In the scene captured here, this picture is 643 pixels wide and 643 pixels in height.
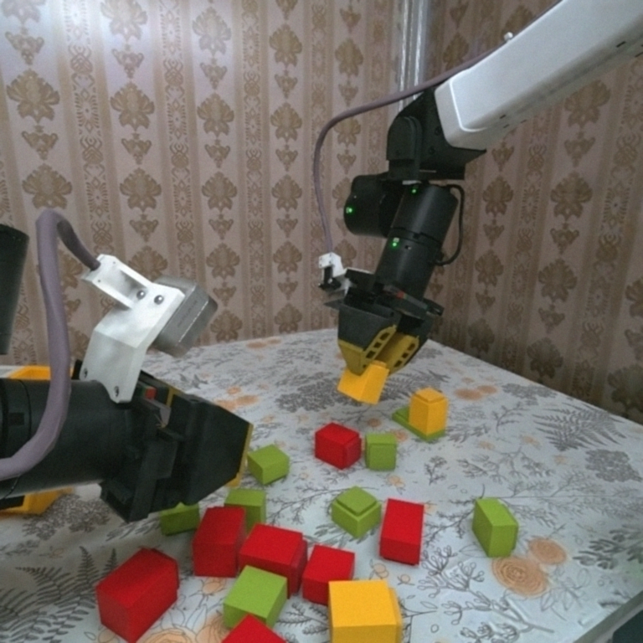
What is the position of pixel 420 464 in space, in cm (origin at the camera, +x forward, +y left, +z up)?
(47.1, -10.9, -15.7)

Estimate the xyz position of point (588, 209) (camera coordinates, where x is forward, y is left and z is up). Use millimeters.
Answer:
(655, -407, 171)

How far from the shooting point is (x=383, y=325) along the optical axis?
0.400m

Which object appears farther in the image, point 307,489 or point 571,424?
point 571,424

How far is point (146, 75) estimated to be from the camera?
724 mm

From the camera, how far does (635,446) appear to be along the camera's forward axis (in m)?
0.511

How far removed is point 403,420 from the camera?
54.5 centimetres

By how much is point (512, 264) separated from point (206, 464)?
70.2 centimetres

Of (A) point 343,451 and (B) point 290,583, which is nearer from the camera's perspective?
(B) point 290,583

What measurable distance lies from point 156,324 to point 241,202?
2.183 feet

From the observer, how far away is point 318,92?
2.851 feet

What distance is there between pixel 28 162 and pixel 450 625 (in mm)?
813

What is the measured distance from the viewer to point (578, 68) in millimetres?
302

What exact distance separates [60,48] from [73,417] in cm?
70.7

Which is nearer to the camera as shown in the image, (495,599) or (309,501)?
(495,599)

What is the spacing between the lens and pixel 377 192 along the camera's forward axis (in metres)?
0.473

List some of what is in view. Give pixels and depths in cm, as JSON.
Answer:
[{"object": "red toy brick", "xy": [141, 579], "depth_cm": 28.5}, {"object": "small green toy brick", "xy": [497, 521], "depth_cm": 34.3}]

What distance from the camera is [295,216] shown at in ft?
2.988
